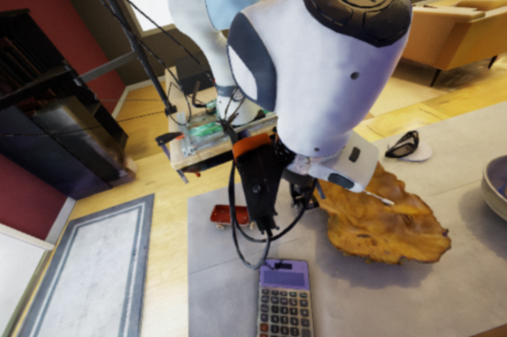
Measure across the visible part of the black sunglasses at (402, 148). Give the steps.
Real span ≈ 9.7 cm
Edges: (392, 157), (419, 134)
Span in pixels = sqrt((419 - 392)^2 + (157 - 134)^2) = 35 px
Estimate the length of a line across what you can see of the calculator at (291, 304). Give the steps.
Real span ≈ 9.9 cm
Edges: (258, 304), (311, 304)
Span in pixels = 311 - 258 = 53 px
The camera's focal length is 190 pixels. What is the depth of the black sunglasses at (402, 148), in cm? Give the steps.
Distance = focal length * real span / span in pixels = 190 * 9.7 / 35 = 52.7 cm
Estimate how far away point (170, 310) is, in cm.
103.5
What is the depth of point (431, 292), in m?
0.332
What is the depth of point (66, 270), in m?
1.301
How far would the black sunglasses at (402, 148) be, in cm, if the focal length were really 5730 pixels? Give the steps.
Distance = focal length * real span / span in pixels = 5730 * 9.7 / 35 = 1588.0 cm
